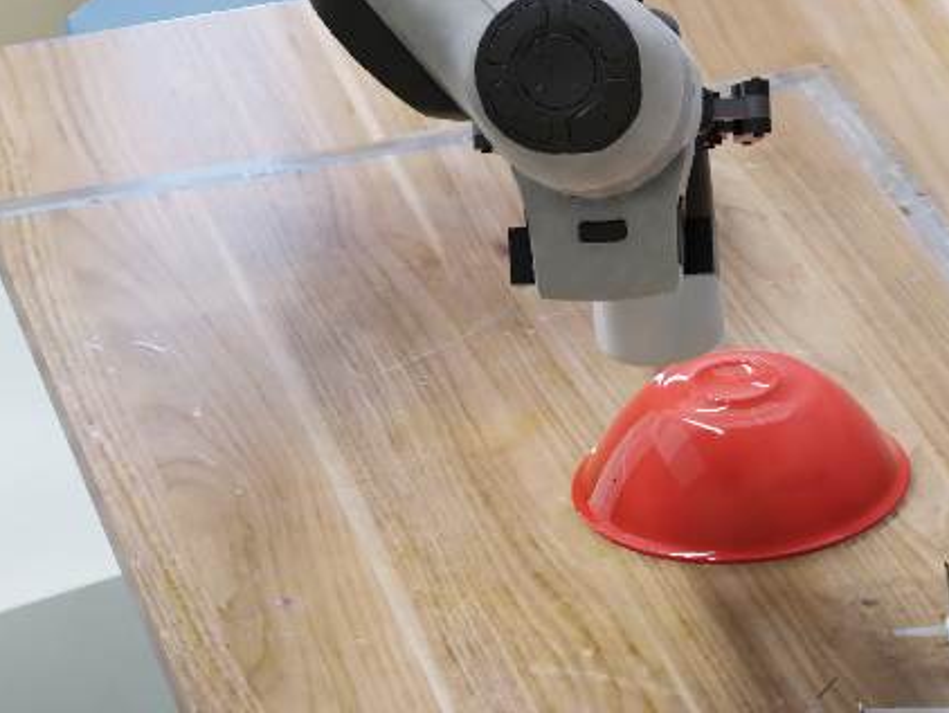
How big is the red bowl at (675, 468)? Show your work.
Physical size ≈ 15.7 cm
Edge pixels: (573, 477), (892, 438)
Size in pixels = sqrt((892 - 573)^2 + (477 - 438)^2) = 321 px
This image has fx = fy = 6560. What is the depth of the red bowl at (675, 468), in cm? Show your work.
Depth = focal length * physical size / size in pixels = 6560 * 15.7 / 321 = 320.8 cm
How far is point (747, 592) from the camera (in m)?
3.094
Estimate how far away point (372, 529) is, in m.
3.173
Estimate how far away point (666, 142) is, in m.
2.820
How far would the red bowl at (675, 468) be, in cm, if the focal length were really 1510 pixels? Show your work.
Depth = focal length * physical size / size in pixels = 1510 * 15.7 / 321 = 73.9 cm
